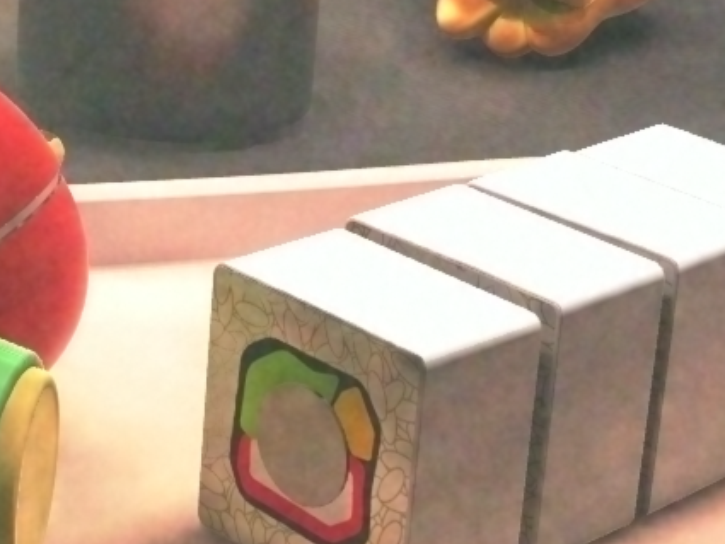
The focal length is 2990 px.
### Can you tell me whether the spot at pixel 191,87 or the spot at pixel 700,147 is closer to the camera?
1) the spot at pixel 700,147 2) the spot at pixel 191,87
1) the spot at pixel 700,147

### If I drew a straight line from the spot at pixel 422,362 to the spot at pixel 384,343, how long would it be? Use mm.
6 millimetres.

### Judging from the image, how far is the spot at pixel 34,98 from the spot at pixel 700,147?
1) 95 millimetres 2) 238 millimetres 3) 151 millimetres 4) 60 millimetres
3) 151 millimetres

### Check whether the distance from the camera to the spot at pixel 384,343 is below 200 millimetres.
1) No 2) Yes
1) No

